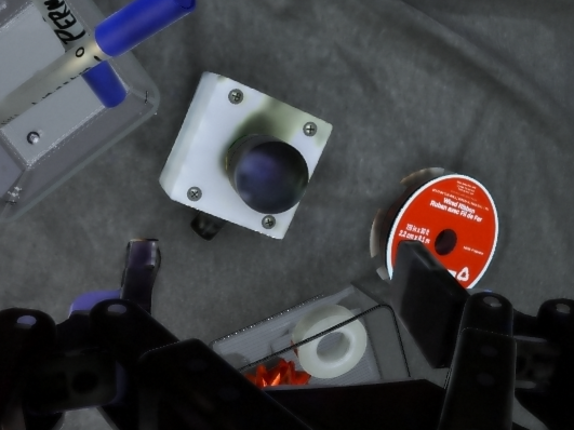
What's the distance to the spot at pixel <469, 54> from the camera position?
371 mm.
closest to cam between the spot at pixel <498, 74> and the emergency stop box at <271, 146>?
The emergency stop box at <271, 146>.
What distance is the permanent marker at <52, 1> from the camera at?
222 mm.
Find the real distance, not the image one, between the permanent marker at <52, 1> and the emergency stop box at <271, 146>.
122 mm.
